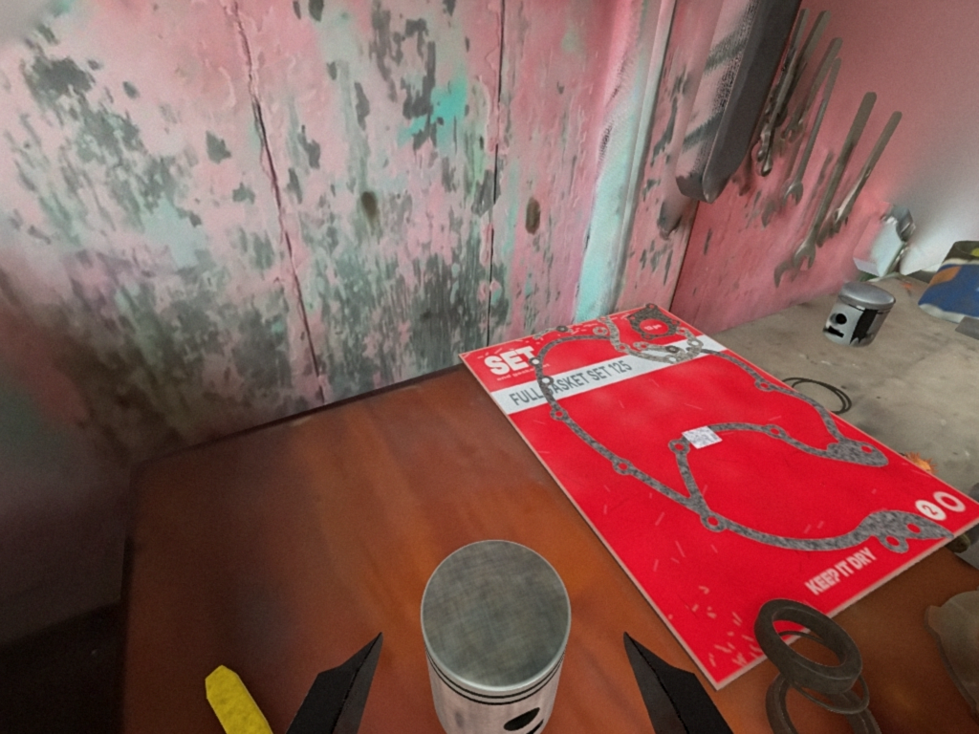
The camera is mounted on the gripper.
the yellow handled brush at (234,693) horizontal side vs hand ... Left
gripper aim correction toward the black oil seal at (833,683) ... Right 14.0 cm; down 3.2 cm
the red gasket pack at (693,530) offset left or right of the fingertips ... Right 11.6 cm
sideways move to pixel (415,661) ... Left 4.0 cm
the black oil seal at (833,683) depth along approach from fingertips ... 1.5 cm
the yellow handled brush at (234,693) along-axis offset from fingertips ... 2.3 cm
sideways offset of pixel (159,576) from fingertips ... Left 18.6 cm
